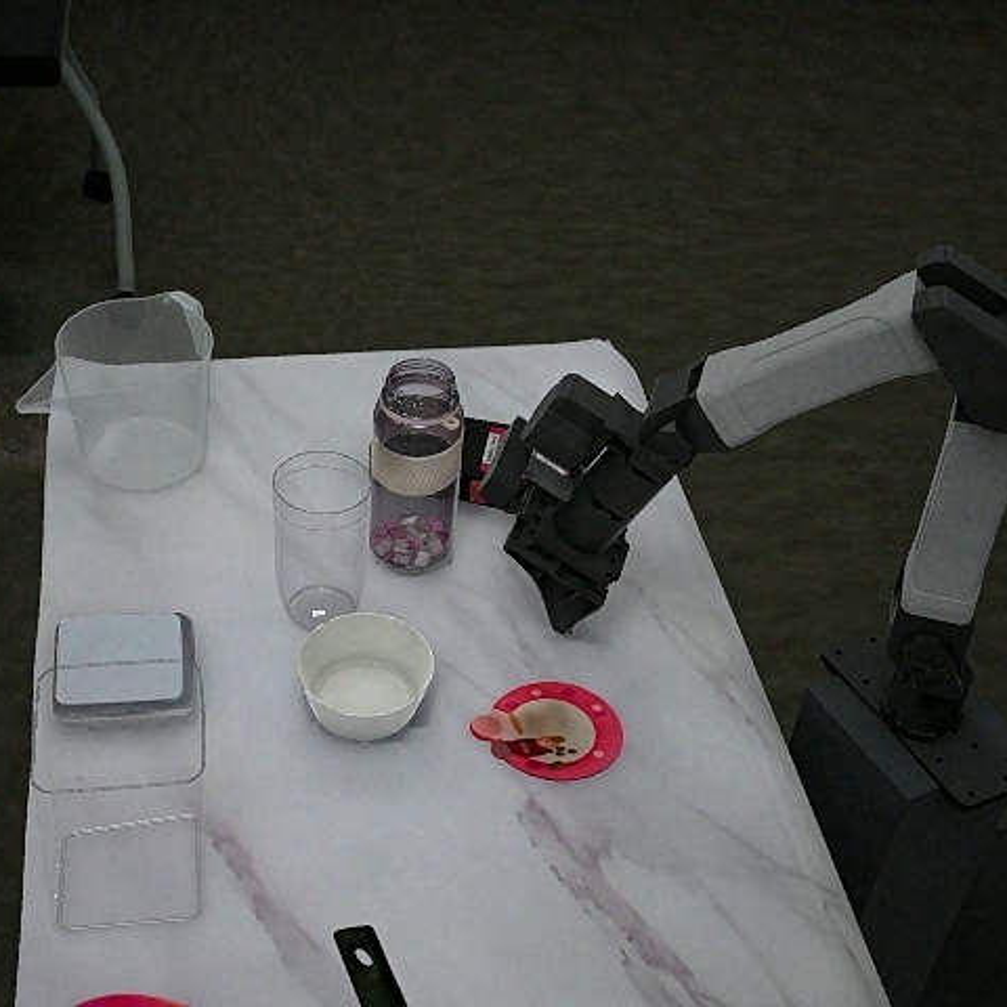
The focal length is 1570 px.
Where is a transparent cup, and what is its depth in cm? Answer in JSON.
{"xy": [319, 540], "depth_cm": 132.9}
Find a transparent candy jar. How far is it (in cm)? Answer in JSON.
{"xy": [403, 508], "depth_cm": 142.8}
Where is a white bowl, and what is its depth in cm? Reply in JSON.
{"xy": [370, 699], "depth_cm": 135.8}
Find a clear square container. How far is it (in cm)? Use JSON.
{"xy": [147, 848], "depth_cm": 110.6}
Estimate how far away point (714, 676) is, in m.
1.407
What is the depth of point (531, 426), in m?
1.291
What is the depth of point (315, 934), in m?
1.178
